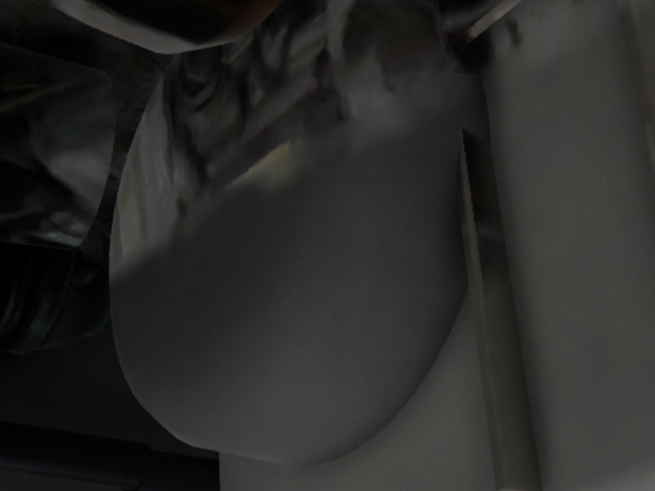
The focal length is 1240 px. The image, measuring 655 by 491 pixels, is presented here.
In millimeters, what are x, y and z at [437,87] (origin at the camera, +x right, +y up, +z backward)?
(43, 62, -488)

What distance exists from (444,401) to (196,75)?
0.622 feet

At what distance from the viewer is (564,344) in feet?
1.429

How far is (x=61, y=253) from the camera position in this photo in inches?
27.90

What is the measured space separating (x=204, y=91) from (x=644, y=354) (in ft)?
0.779

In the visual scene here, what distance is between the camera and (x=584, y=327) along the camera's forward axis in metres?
0.429

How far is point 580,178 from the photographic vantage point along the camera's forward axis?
447 millimetres

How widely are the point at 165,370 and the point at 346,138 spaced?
0.135 metres

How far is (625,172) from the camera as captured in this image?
0.430m

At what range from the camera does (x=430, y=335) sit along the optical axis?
48.5cm

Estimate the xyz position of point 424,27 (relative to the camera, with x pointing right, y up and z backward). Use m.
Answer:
(0.039, 0.089, -0.509)

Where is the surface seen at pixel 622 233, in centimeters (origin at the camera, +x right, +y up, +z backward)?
(10.1, 0.4, -42.5)

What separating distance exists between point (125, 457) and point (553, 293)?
38.1cm

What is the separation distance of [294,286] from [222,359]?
0.049m

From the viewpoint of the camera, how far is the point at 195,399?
20.09 inches

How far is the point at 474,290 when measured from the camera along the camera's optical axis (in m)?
0.456

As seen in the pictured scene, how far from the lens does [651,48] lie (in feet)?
1.372

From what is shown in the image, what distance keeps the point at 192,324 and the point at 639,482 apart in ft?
0.650
